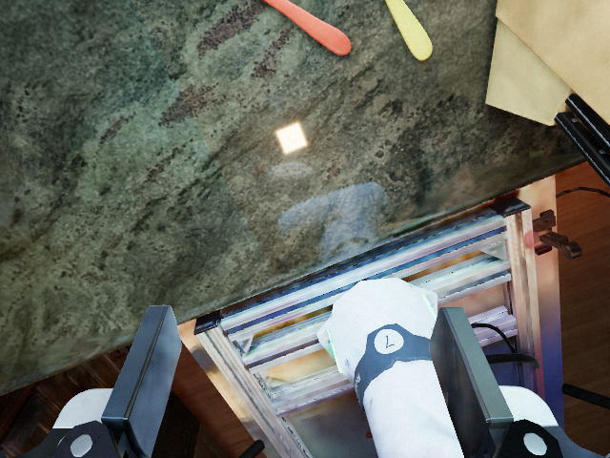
[request] Which is the more faraway one, the spot at pixel 457,271 or the yellow green utensil seen at 420,52?
[reply] the spot at pixel 457,271
[request] The red knife seen at 326,36 is how far from the spot at pixel 457,271?
[reply] 39.4 cm
[request] I want to know how far the red knife seen at 326,36 is from the camera.
[reply] 38.4 cm
[request] What distance separates the spot at pixel 462,362 from the camera?
[reply] 10.5 cm
[request] how much further back is the spot at pixel 498,326 compared to the spot at pixel 298,182
[reply] 16.2 cm
[request] Identify whichever of the spot at pixel 494,344 and the spot at pixel 306,240 lies farther from the camera.
[reply] the spot at pixel 494,344
